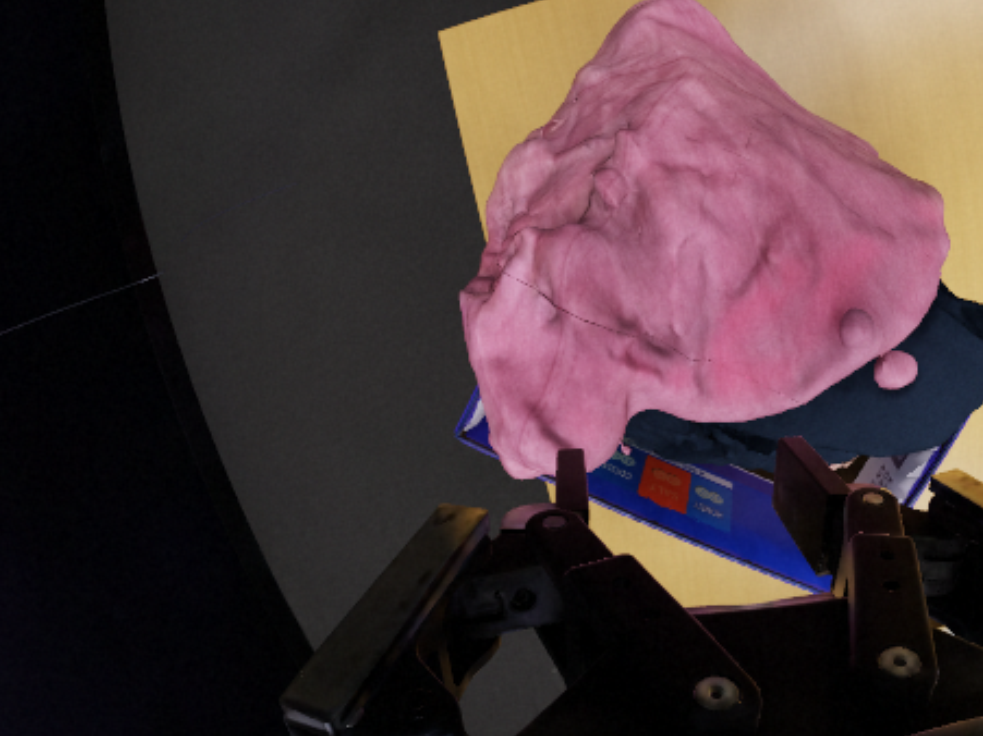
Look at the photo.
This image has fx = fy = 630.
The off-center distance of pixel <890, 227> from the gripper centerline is 0.10 m right.
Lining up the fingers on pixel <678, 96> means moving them 0.01 m right and 0.12 m up.
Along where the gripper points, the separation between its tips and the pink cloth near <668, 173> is 0.07 m.
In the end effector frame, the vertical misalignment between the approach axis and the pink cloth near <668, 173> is 0.08 m up.
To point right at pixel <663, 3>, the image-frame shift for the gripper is up.
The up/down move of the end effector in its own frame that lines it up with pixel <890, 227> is 0.07 m up.
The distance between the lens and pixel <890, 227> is 0.22 m.
